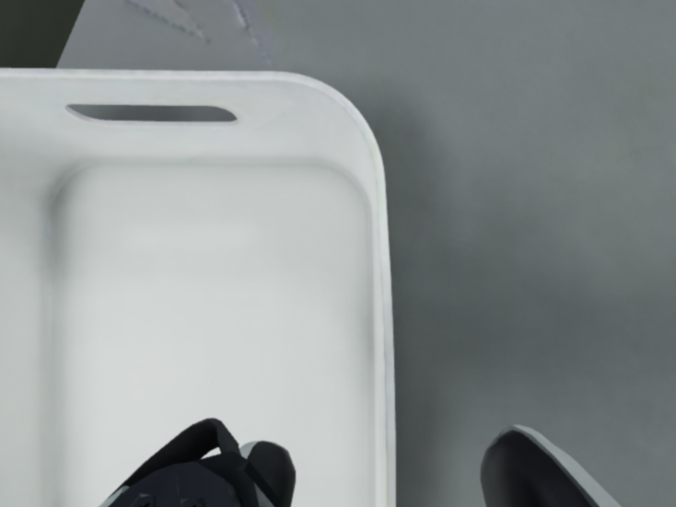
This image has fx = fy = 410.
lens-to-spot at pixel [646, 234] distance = 0.215 m.
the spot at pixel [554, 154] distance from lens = 0.225 m.
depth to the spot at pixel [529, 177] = 0.226 m.
